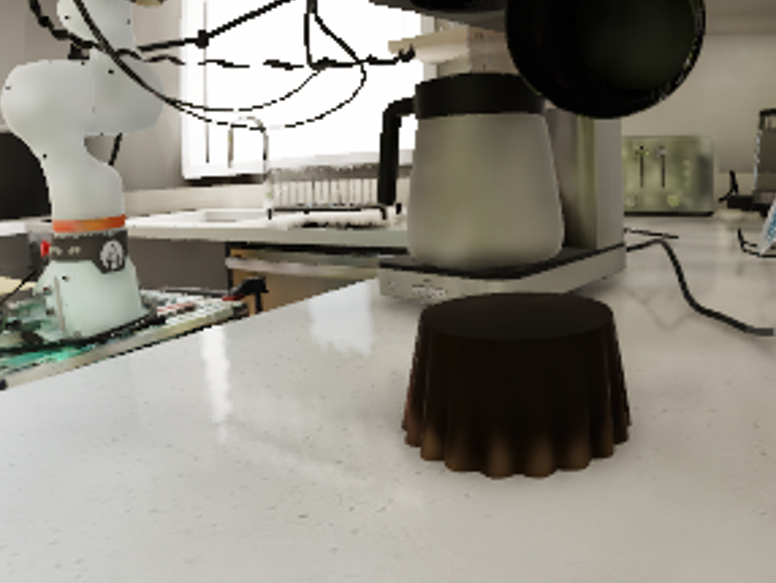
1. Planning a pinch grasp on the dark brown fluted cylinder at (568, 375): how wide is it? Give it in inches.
4.1
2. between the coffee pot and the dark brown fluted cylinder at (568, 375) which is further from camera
coffee pot
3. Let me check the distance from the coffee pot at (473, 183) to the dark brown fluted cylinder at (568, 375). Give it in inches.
11.6
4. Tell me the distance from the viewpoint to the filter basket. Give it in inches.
17.3
